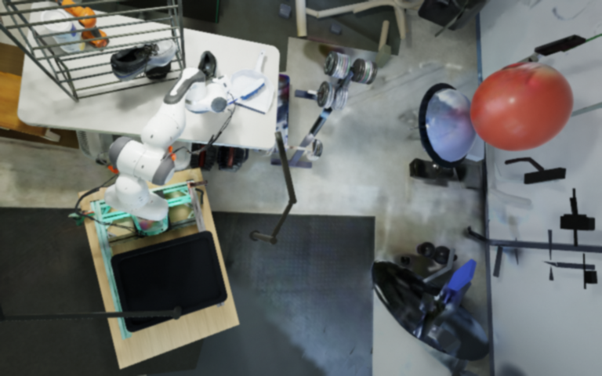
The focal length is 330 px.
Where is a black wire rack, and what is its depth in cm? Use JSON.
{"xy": [173, 34], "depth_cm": 160.1}
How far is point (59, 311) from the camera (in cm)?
220.9
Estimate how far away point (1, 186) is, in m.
2.176
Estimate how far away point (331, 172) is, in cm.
290.6
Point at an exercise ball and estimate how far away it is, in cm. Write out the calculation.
Position in the image: (532, 121)
Opposite edges: (522, 62), (522, 151)
Apparent size = 151 − 62 = 89 px
Physical size ≈ 55.8 cm
Depth = focal length × physical size / apparent size = 330 × 55.8 / 89 = 206.9 cm
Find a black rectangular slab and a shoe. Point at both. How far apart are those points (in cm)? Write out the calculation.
Black rectangular slab: pixel (160, 264), depth ≈ 160.0 cm
Shoe: pixel (139, 61), depth ≈ 136.7 cm
Difference across the image ≈ 89.6 cm
Depth difference = 160.0 − 136.7 = 23.3 cm
Total distance = √(difference across the image² + depth difference²) = √(89.6² + 23.3²) = 92.6 cm
